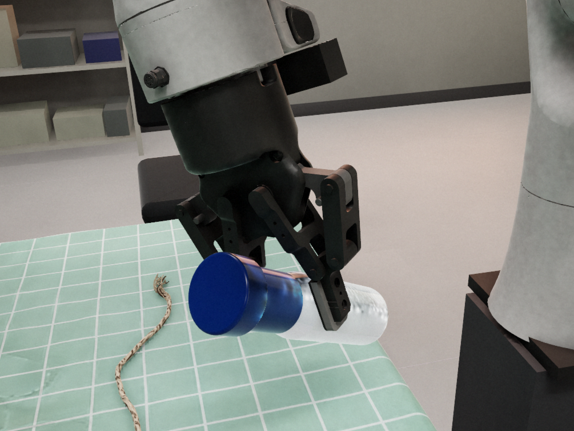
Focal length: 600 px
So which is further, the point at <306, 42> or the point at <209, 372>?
The point at <209, 372>.
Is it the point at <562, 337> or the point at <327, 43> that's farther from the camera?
The point at <562, 337>.
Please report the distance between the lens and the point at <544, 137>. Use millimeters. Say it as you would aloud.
Five hundred twenty-two millimetres.
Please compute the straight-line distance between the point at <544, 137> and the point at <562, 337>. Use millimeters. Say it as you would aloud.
One hundred eighty-eight millimetres.
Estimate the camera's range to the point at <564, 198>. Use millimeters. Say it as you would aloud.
Five hundred twenty-two millimetres.
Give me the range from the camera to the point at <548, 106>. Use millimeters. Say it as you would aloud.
Five hundred fourteen millimetres.
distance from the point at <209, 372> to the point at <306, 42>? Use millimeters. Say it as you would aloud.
Three hundred twenty-three millimetres.
